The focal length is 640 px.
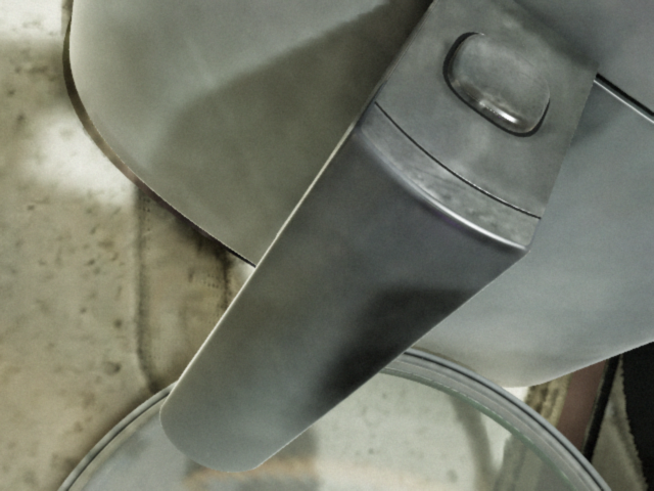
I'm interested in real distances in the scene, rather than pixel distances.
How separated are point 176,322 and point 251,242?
1.68 inches

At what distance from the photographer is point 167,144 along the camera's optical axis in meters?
0.205

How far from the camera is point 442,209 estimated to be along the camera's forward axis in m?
0.094

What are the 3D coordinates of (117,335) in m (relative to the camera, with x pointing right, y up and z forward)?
(-0.074, -0.031, 0.225)

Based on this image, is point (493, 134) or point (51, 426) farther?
point (51, 426)

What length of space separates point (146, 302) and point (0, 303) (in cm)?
4.8

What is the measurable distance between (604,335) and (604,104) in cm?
9.3

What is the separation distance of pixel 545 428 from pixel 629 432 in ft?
0.161

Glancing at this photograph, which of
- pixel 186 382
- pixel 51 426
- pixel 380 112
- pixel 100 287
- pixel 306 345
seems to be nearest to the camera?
pixel 380 112

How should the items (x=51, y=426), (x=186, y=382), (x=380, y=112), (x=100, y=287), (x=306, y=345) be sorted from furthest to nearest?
1. (x=100, y=287)
2. (x=51, y=426)
3. (x=186, y=382)
4. (x=306, y=345)
5. (x=380, y=112)

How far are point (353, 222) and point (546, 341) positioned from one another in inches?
4.94

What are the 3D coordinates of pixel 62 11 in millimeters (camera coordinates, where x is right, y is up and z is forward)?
(-110, 98, 266)

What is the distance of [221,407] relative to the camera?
0.158 m

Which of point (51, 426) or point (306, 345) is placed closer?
point (306, 345)

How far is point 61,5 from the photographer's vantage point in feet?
0.877

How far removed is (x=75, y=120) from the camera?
0.250 m

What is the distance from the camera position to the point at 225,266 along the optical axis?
0.817 feet

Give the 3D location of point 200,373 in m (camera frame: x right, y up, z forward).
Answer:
(-0.030, -0.031, 0.153)

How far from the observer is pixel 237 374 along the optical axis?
0.475 ft

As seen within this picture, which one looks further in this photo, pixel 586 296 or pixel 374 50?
pixel 586 296

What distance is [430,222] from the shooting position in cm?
9.6

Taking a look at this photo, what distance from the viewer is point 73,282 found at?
8.90 inches

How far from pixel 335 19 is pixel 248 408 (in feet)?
0.299
